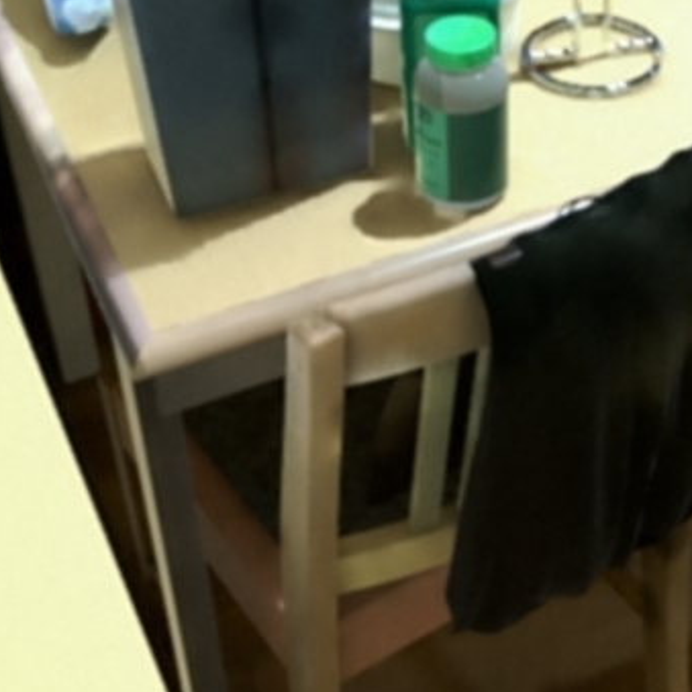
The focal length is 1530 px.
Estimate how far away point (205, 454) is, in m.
1.55
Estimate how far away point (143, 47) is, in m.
1.23
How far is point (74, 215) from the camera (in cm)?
138.6
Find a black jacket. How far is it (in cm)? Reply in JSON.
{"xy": [619, 470], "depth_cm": 122.8}
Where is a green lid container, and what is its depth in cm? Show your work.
Pixel: (452, 64)
Endpoints: (462, 16), (462, 210)
Size in pixels = 210 - 16 = 194 px
Physical size ≈ 16.8 cm
Depth = focal length · physical size / size in pixels = 1530 · 16.8 / 194 = 132.5 cm
